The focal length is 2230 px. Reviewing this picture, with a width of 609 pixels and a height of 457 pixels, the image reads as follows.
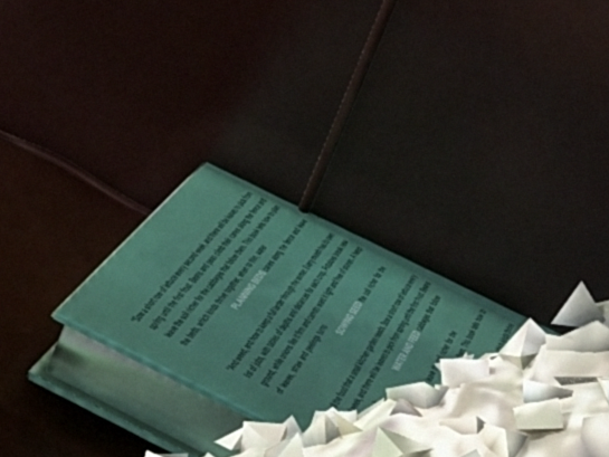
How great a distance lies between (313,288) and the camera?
2.449 feet

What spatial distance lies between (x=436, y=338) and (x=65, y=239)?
133 mm

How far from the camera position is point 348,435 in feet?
1.006

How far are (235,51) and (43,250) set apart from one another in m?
0.096

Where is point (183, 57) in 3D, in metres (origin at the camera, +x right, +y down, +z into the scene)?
(-0.042, -0.060, 0.784)

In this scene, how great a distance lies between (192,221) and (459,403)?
1.503 ft

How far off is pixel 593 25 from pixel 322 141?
0.111m

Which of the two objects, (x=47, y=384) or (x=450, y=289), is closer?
(x=47, y=384)

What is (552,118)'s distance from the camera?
746 millimetres

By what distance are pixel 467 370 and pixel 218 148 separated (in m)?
0.498

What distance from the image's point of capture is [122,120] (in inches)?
31.78

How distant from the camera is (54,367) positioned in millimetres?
675

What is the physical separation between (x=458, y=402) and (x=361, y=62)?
46.2 centimetres

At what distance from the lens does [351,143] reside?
779 millimetres

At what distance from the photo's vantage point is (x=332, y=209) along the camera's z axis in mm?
796

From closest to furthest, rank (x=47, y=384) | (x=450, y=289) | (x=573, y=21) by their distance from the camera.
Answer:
1. (x=47, y=384)
2. (x=573, y=21)
3. (x=450, y=289)

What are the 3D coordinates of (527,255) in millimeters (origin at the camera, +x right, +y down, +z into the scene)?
(78, 9, 778)

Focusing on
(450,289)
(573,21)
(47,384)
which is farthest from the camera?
(450,289)

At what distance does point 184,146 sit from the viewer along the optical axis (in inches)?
31.63

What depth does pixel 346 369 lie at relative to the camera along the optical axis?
0.705 meters

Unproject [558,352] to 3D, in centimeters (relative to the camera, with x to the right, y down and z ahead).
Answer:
(3.5, 1.7, 30.3)

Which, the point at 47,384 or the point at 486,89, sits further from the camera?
the point at 486,89
